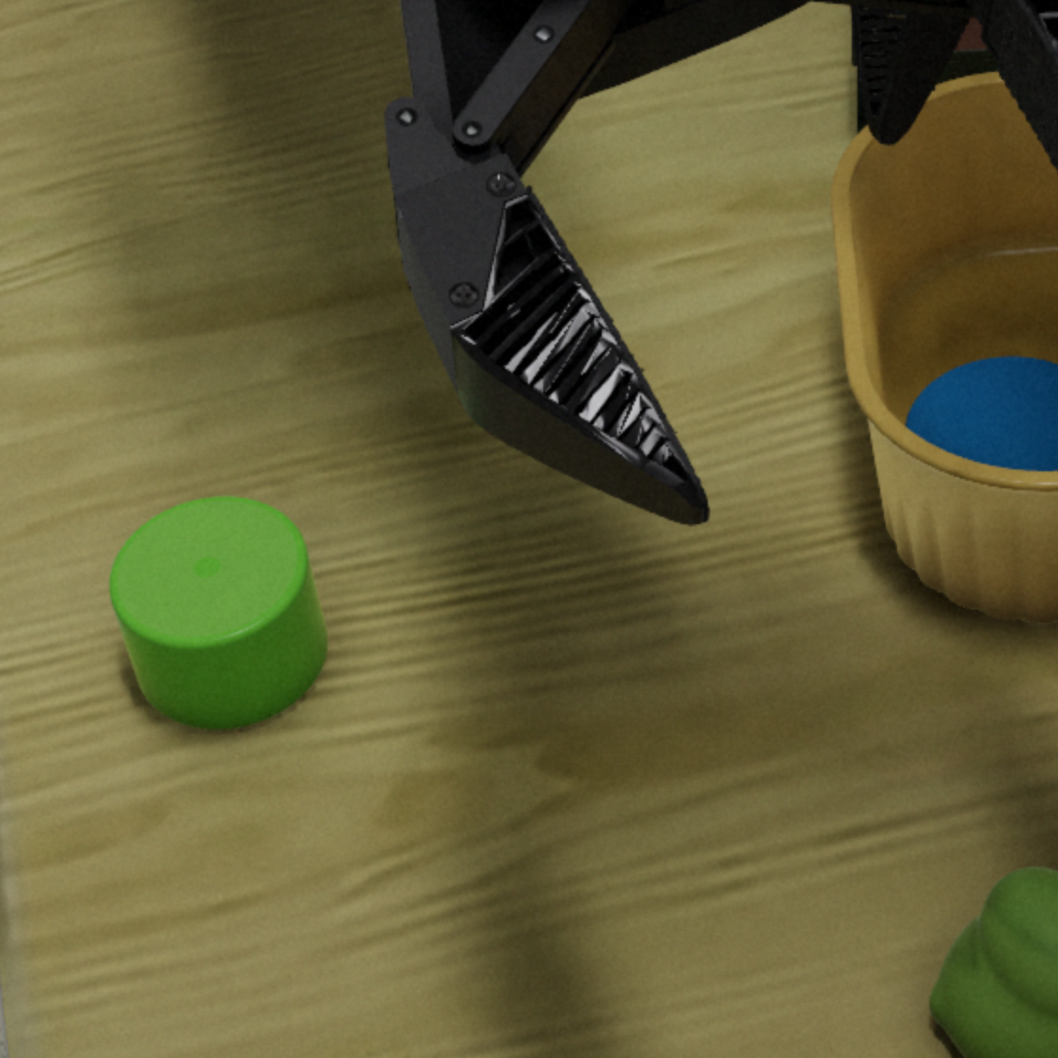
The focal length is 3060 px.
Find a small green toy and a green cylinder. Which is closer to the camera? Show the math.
Small green toy: at (1040, 1011), depth ~ 69.4 cm
Green cylinder: at (258, 640), depth ~ 80.4 cm
Comparison: 69.4 < 80.4
Closer: small green toy
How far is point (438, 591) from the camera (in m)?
0.85
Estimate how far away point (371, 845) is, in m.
0.79
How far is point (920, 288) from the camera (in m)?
0.90
